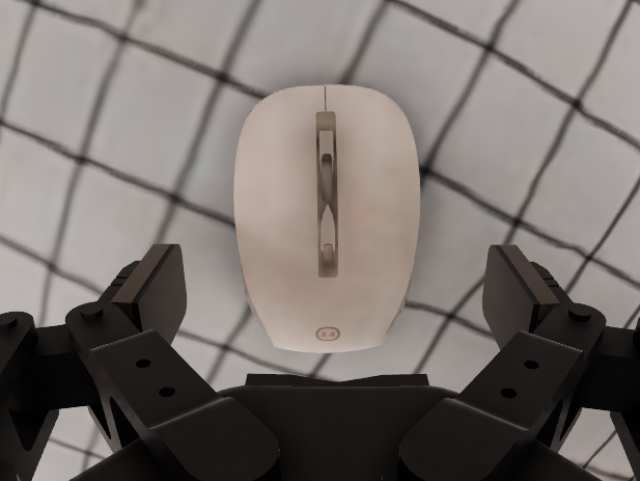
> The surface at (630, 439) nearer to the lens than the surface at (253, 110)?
Yes.
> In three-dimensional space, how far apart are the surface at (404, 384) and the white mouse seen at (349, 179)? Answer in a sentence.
The distance from the surface at (404, 384) to the white mouse seen at (349, 179) is 8.3 cm.
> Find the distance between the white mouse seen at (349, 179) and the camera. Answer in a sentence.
Along the camera's viewing axis, the white mouse seen at (349, 179) is 16.1 cm out.
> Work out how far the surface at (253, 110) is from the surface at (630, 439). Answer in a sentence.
Going straight from the surface at (253, 110) to the surface at (630, 439) covers 13.9 cm.
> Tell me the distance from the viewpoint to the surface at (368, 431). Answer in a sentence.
In this image, the depth of the surface at (368, 431) is roughly 7.7 cm.
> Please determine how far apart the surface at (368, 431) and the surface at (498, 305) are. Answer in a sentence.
A string stretched from the surface at (368, 431) to the surface at (498, 305) would measure 7.2 cm.
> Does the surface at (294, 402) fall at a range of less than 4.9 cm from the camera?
No.
